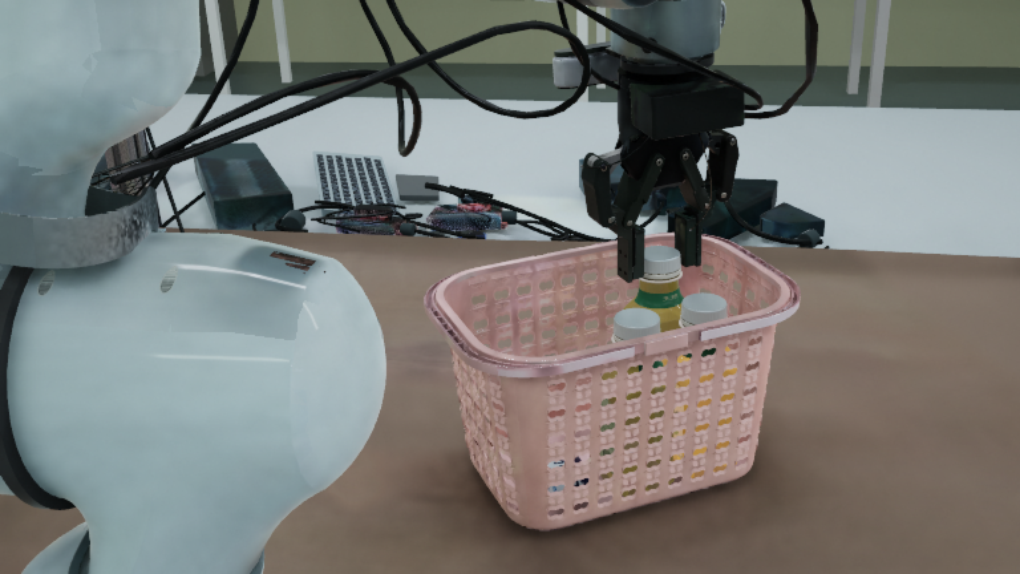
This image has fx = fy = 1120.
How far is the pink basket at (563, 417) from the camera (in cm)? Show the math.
Actual span ≈ 27.0 cm
Edge pixels: (462, 413), (775, 328)
Span in the image = √((775 - 462)² + (413 - 328)²) = 324 px
Depth = focal length × actual span / span in the image = 1120 × 27.0 / 324 = 93.3 cm
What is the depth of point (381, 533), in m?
0.94
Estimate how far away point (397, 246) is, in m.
1.50
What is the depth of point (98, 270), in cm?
42.3
